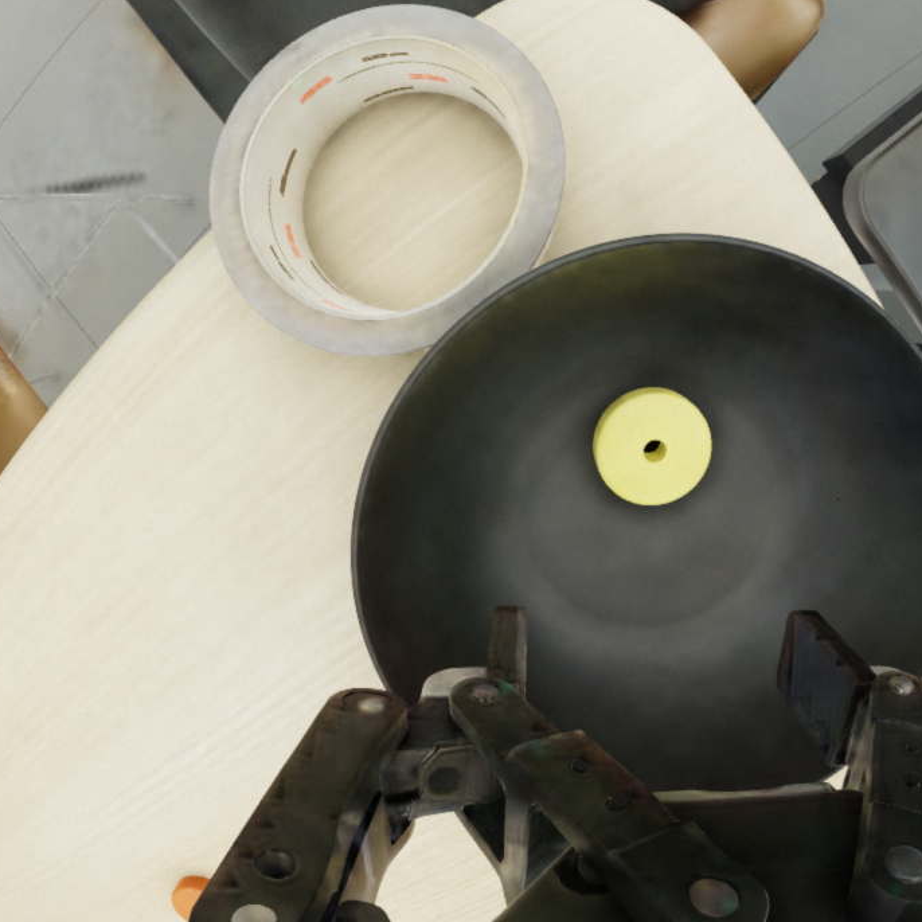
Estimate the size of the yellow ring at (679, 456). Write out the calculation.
Physical size ≈ 3.7 cm
Edges: (610, 487), (693, 404)
Size in pixels = √((693 - 610)² + (487 - 404)²) = 117 px
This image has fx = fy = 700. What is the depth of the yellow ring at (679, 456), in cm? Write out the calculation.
Depth = focal length · physical size / size in pixels = 700 · 3.7 / 117 = 22.1 cm
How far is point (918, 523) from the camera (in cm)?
19.2
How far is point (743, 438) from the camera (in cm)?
22.6
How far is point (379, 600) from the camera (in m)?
0.183
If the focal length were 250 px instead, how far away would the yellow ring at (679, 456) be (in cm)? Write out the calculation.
Depth = focal length · physical size / size in pixels = 250 · 3.7 / 117 = 7.9 cm
